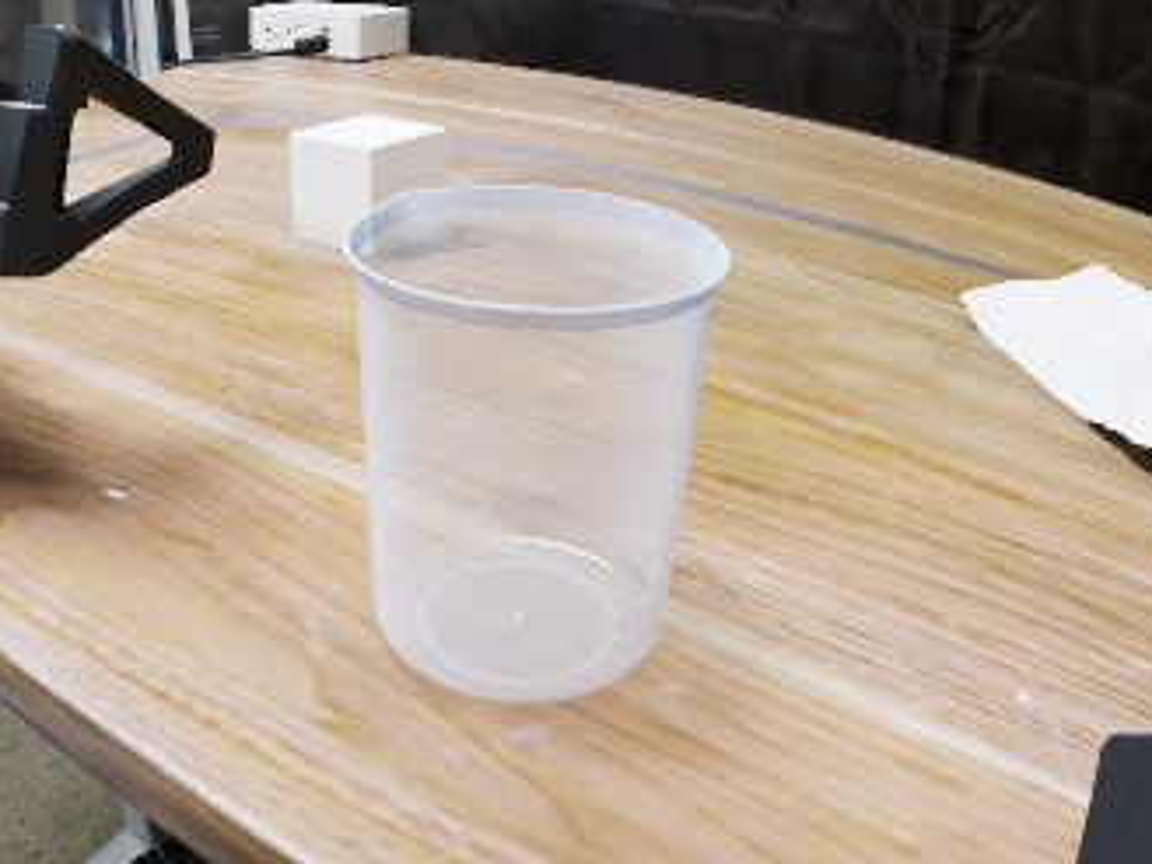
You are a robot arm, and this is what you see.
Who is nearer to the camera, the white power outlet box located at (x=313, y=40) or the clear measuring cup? the clear measuring cup
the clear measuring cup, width around 6.6 cm
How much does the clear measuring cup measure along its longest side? around 11.6 cm
